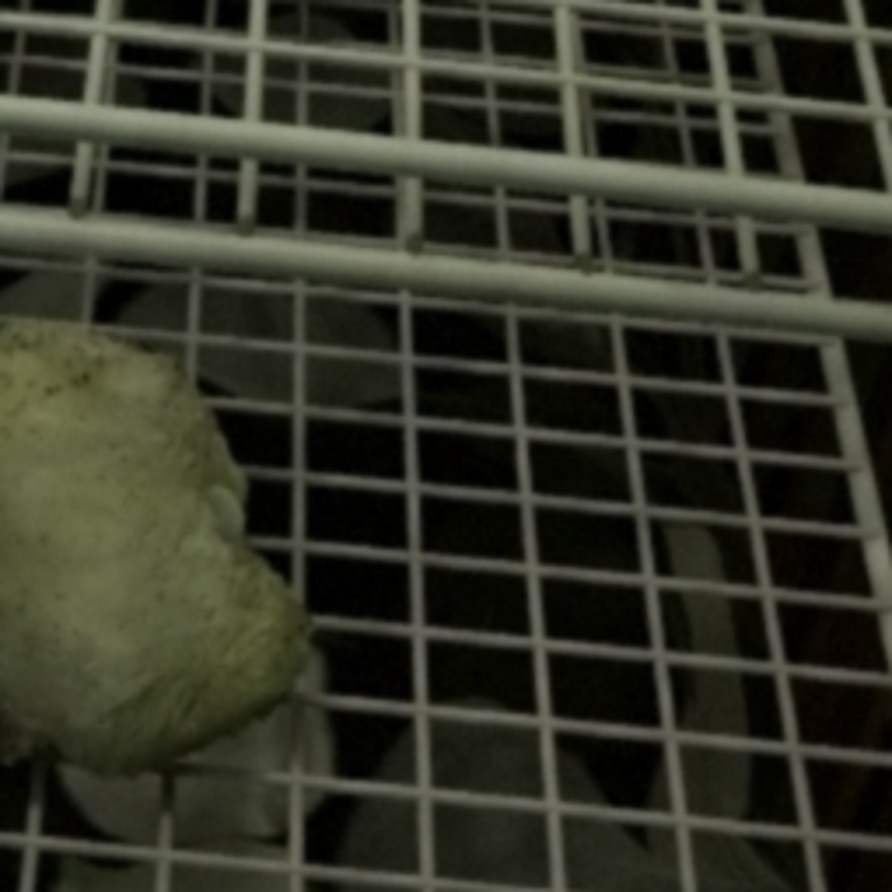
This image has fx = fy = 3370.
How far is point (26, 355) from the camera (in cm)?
68.8
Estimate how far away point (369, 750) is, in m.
0.929
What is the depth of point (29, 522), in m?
0.673
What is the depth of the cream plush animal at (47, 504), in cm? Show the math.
Actual size ~ 9.4 cm
Edges: (26, 322), (77, 765)
Size in pixels = sqrt((77 - 26)**2 + (765 - 322)**2) = 446 px
Depth = focal length * actual size / size in pixels = 3370 * 9.4 / 446 = 71.0 cm
